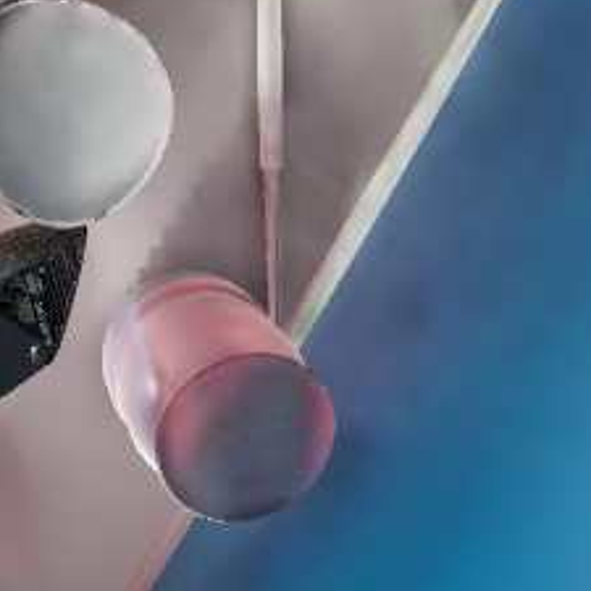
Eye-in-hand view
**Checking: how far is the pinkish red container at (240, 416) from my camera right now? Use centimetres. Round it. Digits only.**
21

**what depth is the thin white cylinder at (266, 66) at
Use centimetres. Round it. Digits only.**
27

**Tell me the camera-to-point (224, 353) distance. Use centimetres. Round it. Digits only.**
21

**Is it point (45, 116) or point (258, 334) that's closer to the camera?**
point (45, 116)

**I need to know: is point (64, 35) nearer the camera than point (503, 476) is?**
Yes

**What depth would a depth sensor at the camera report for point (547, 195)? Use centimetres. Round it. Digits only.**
22

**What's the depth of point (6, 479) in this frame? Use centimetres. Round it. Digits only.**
28

